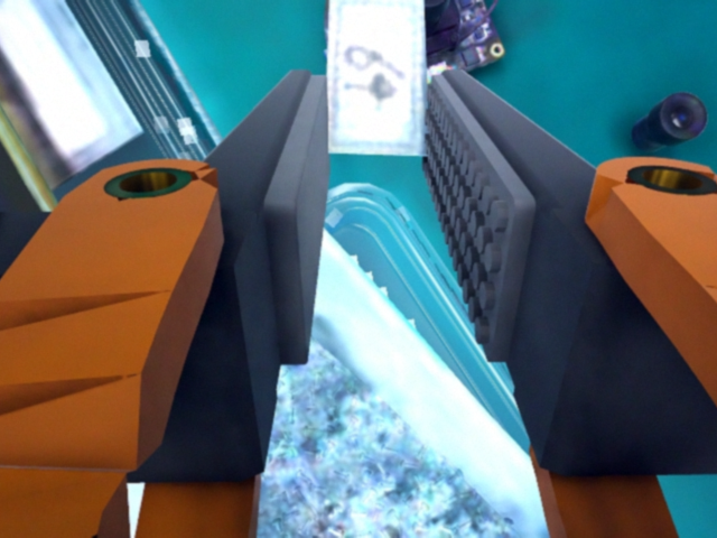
Say how much deeper the small black cylinder seen at (679, 118) sits than the surface at (205, 430). Reply in plain English. I'd say 10.9 centimeters.
what is distance of the surface at (636, 28) to the camera
Reply in plain English. It's about 17.3 centimeters away.
Work out how far the small black cylinder seen at (679, 118) is from the surface at (357, 54). Reply in plain English. Close to 10.5 centimeters.
Camera-wise, the surface at (575, 36) or the surface at (357, 54), which is closer? Reply in plain English. The surface at (357, 54) sits closer.
How far is it from the surface at (590, 44) over to the surface at (636, 28)? Reply in plain English. Best guess: 1.7 centimeters.
how far away is the surface at (575, 36) from the surface at (74, 40)
Reply in plain English. They're about 15.9 centimeters apart.
Distance of the surface at (205, 430) relative to the surface at (281, 73)? Reply in plain English. Straight line: 15.1 centimeters.
